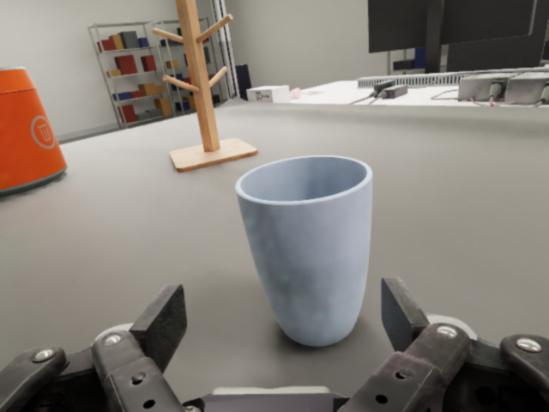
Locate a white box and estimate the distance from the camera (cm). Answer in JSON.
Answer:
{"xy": [263, 95], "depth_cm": 134.5}

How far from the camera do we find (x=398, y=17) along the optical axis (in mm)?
1357

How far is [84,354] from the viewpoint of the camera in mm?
106

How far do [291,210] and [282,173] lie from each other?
0.07 meters

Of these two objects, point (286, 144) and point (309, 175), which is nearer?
point (309, 175)

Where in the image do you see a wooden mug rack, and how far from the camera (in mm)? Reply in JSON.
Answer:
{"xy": [199, 80], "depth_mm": 629}

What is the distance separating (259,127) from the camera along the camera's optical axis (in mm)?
911

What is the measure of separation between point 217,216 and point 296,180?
0.21 metres

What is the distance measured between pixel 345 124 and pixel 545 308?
25.36 inches

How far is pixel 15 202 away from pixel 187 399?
567 mm

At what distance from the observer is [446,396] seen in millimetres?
96

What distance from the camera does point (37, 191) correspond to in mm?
626

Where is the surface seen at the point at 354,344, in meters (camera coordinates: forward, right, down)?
(0.212, 0.050, 0.087)

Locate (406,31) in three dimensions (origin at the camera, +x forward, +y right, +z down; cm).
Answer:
(135.4, 52.8, -70.1)

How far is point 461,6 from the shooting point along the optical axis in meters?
1.19

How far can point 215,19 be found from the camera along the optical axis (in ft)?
4.45

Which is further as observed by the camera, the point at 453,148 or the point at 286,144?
the point at 286,144

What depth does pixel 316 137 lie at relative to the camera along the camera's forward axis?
720 millimetres

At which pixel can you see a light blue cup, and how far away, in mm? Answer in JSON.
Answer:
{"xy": [316, 262], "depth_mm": 173}

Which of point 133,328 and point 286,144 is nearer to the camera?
point 133,328
